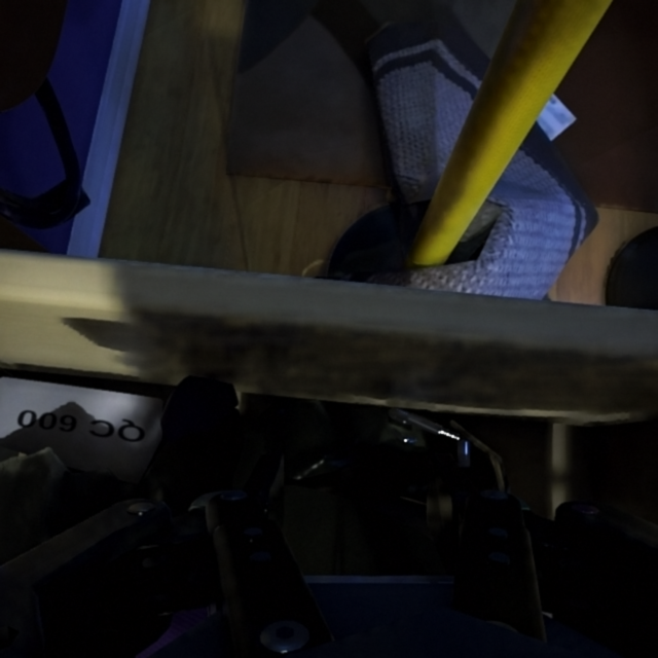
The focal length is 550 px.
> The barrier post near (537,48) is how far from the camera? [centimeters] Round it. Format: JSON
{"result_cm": 42}
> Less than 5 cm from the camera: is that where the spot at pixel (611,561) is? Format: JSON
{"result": false}
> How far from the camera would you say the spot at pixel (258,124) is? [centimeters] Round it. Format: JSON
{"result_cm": 119}
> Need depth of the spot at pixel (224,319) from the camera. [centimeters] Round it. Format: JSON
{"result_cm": 13}
